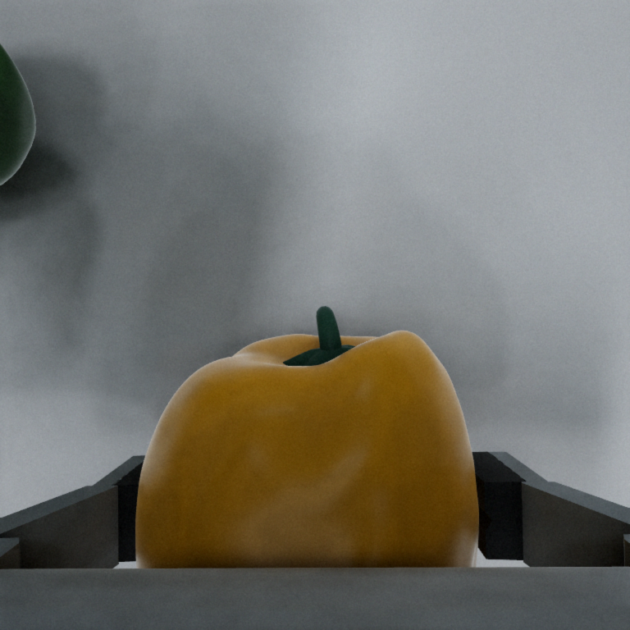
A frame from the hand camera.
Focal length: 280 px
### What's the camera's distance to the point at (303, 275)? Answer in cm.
Somewhere near 11.1 centimetres.

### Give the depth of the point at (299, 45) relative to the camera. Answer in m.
About 0.111 metres.

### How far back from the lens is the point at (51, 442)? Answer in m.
Roughly 0.112 metres.

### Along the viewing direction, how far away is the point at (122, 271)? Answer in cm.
It's 11.2 centimetres away.

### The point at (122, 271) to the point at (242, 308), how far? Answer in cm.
5.1 centimetres

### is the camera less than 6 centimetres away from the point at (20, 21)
Nope.

